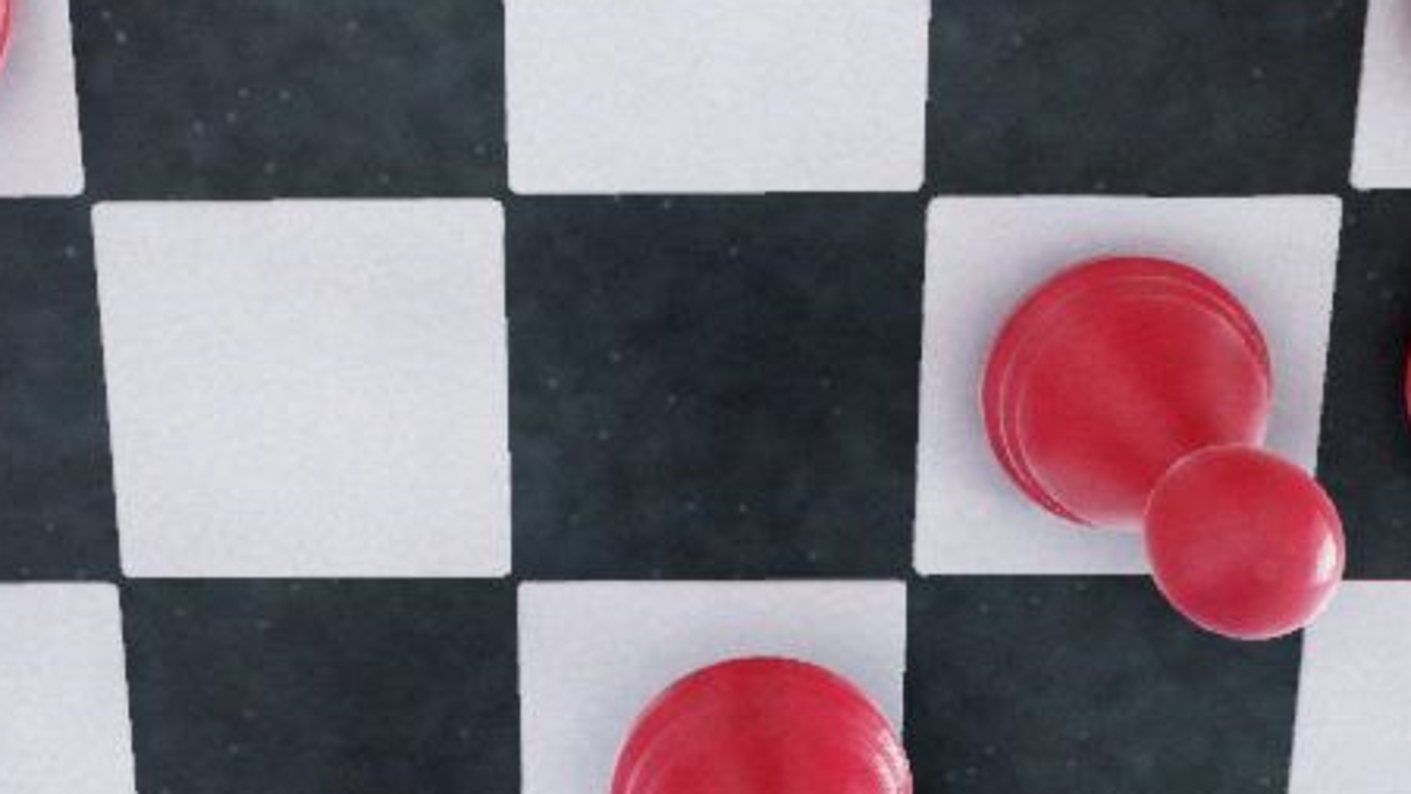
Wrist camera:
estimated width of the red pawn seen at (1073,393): 1.3cm
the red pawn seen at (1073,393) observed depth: 8.1cm
